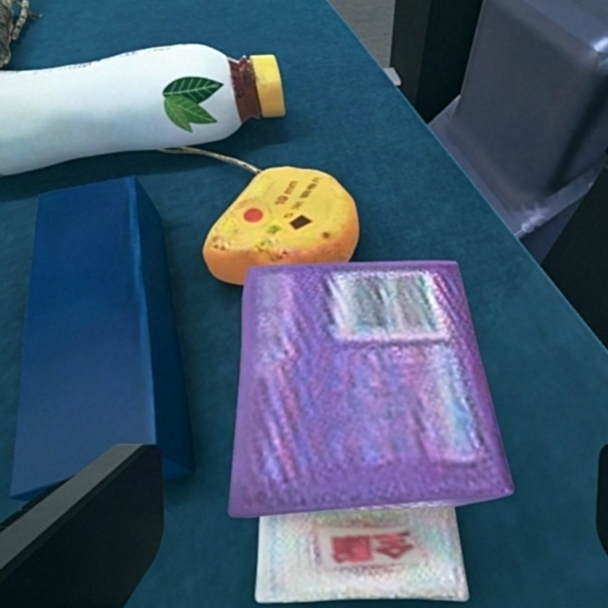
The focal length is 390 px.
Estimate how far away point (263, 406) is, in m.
0.100
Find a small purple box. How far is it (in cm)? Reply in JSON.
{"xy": [331, 426], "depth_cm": 9.7}
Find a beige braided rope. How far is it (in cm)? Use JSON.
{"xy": [7, 28], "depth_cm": 37.9}
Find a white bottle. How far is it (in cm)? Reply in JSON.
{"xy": [73, 125], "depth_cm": 24.9}
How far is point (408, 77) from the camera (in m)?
0.616
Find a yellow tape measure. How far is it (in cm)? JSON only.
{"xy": [248, 232], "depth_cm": 19.9}
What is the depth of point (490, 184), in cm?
49.7
